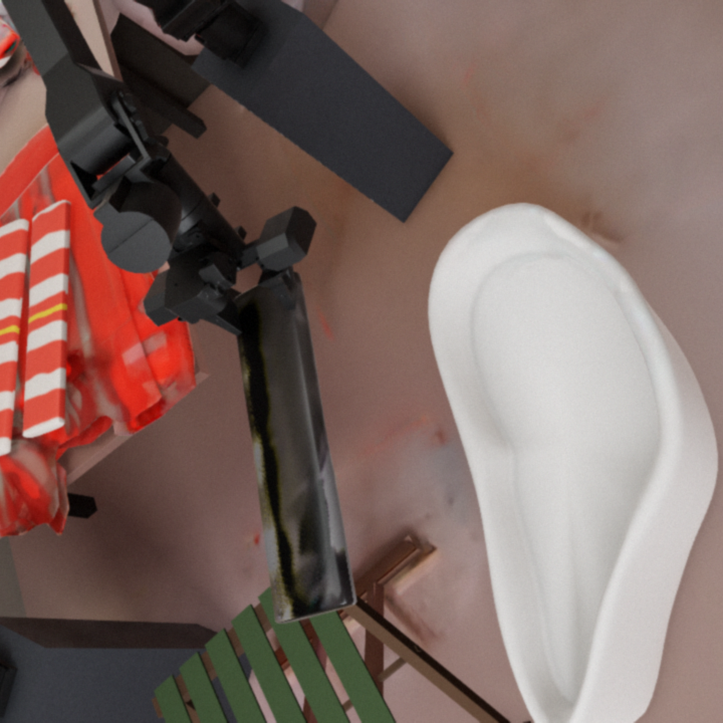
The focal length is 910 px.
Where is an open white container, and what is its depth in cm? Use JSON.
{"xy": [617, 443], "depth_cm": 104.8}
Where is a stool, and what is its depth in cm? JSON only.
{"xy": [189, 707], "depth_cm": 116.4}
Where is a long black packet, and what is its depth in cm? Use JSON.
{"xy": [292, 377], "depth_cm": 86.5}
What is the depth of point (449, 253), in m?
1.148
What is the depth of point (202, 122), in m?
1.870
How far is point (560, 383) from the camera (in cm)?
109.7
